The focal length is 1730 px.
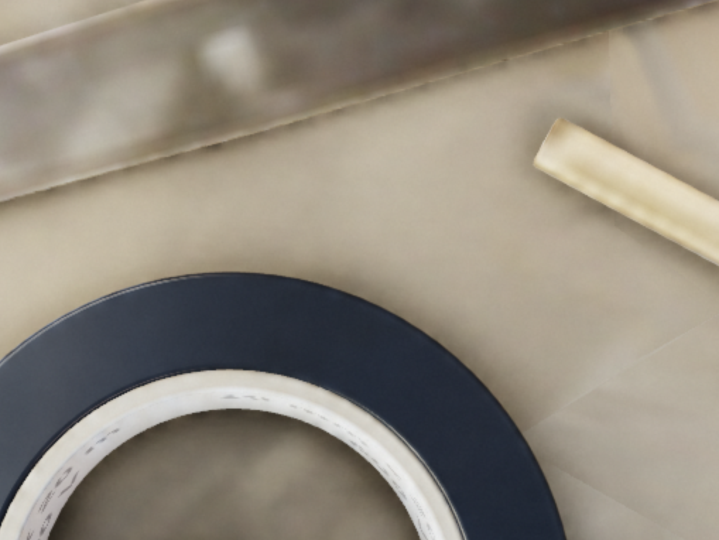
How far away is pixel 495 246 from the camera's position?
6.48 inches

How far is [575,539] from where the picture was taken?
6.32 inches

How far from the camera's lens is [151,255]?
0.535 feet

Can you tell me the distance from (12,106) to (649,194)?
0.060 meters

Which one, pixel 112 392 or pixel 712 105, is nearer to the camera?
pixel 112 392

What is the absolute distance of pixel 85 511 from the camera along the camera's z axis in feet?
0.521

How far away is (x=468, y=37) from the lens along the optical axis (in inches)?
6.53

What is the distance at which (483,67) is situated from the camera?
0.167m

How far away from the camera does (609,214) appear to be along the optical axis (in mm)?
166

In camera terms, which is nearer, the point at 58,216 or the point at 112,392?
the point at 112,392

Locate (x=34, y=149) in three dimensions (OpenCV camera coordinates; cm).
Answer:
(-3.1, -1.1, 16.2)

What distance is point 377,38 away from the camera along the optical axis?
165 millimetres

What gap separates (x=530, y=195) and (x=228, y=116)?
30mm

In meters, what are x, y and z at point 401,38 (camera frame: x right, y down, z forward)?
(0.004, -0.022, 0.165)

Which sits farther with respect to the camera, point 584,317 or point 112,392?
point 584,317

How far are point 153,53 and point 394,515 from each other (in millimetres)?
49
